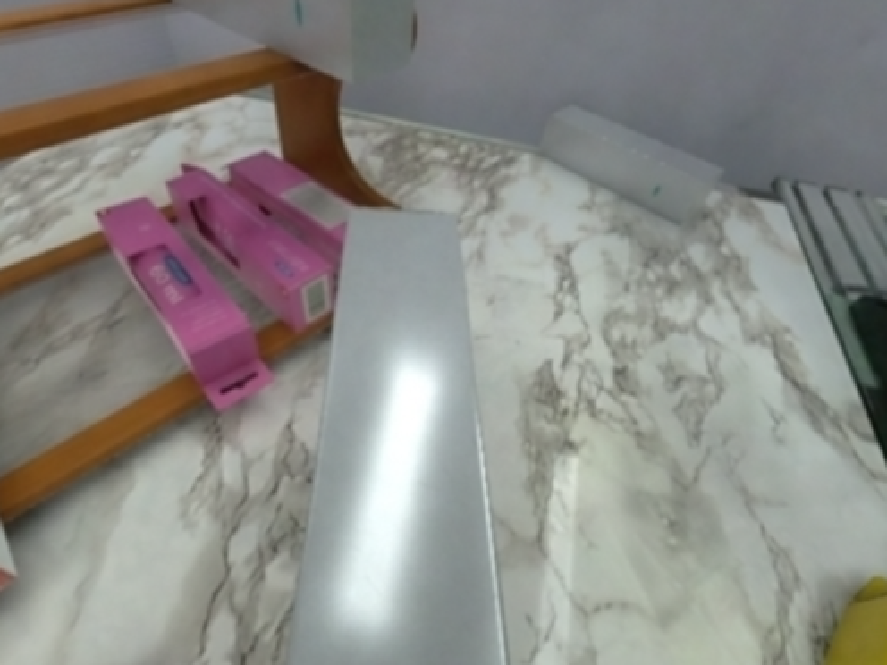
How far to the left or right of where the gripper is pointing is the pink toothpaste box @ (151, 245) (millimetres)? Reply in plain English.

The side-to-side move that centers the gripper on the pink toothpaste box @ (151, 245) is 153 millimetres to the left.

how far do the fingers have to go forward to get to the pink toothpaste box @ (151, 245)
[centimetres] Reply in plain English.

Counting only the direction the gripper points, the pink toothpaste box @ (151, 245) is ahead of the jaw tips by 23.3 centimetres.

